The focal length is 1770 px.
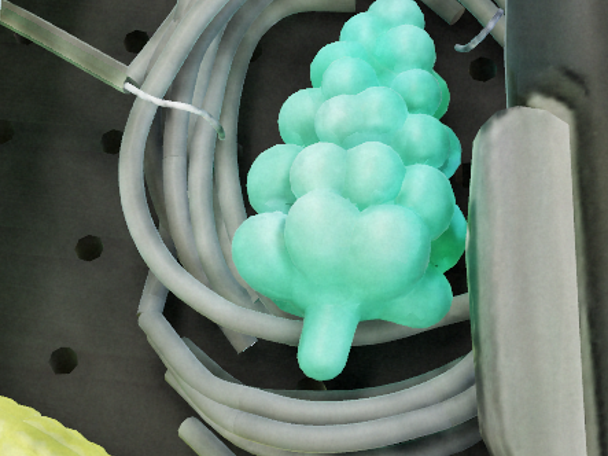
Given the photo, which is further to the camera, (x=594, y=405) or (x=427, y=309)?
(x=427, y=309)

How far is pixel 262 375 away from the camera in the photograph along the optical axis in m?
0.35

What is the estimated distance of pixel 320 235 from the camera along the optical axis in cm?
32.0

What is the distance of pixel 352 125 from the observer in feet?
1.10

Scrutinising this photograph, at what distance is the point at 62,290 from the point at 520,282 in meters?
0.10

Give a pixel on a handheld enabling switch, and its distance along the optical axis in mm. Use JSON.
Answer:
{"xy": [605, 305], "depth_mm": 302}

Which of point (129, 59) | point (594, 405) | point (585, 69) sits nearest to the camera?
point (594, 405)

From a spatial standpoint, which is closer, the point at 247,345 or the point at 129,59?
the point at 247,345

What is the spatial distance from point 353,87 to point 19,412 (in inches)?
3.51

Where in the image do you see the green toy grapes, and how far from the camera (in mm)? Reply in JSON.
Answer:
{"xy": [354, 206], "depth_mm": 327}

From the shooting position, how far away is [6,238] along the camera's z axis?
371 millimetres

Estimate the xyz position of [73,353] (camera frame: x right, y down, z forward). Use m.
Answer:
(-0.047, 0.026, 0.361)

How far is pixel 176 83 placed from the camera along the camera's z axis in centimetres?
35.6

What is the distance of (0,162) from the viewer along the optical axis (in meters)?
0.38

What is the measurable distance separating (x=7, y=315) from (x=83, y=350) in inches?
0.73

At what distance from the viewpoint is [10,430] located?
1.050 ft

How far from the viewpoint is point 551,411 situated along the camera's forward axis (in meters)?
0.29

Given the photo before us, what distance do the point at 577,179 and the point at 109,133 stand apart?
114mm

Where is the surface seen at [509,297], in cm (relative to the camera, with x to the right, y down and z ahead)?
(3.5, 1.2, 30.6)
